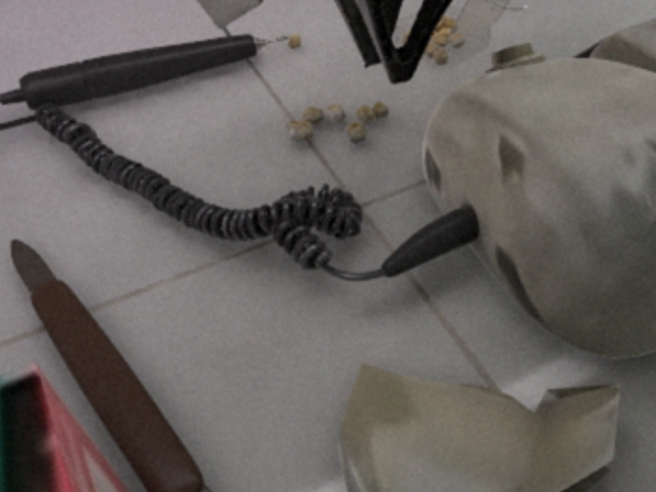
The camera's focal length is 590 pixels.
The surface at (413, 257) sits 25.8 centimetres from the camera.
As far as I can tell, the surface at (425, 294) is 27.6 centimetres from the camera.
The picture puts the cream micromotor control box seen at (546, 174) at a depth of 22.1 centimetres.
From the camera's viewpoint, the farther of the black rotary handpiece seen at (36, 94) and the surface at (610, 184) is the black rotary handpiece seen at (36, 94).
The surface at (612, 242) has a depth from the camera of 20.6 centimetres.
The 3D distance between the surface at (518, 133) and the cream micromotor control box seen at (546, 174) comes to 2.3 centimetres.
